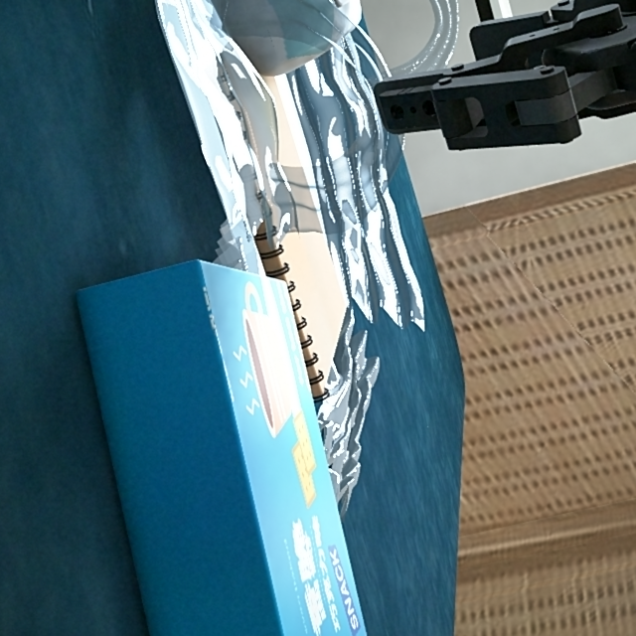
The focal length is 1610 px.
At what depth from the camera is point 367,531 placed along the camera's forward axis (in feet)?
3.221

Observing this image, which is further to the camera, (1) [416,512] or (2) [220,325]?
(1) [416,512]

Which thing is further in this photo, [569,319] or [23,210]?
[569,319]

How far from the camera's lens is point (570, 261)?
65.89 inches

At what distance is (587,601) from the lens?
68.47 inches

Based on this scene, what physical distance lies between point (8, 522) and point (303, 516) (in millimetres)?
175

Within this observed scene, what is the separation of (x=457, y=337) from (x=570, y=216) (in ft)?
0.576

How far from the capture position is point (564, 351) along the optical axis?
169.7 cm

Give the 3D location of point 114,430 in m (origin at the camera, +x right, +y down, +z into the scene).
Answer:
(-0.072, 0.040, 0.570)

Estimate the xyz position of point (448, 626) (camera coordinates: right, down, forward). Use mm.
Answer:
(97, 228, 1188)

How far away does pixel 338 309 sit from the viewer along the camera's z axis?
0.993 metres

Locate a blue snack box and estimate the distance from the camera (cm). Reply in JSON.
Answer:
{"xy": [208, 367], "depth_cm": 56.4}

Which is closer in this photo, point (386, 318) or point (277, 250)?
point (277, 250)

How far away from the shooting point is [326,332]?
0.939m

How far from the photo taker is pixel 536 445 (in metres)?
1.725

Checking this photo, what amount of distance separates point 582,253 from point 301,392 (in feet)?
3.408

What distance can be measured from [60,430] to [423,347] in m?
0.904

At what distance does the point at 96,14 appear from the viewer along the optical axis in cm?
68.7
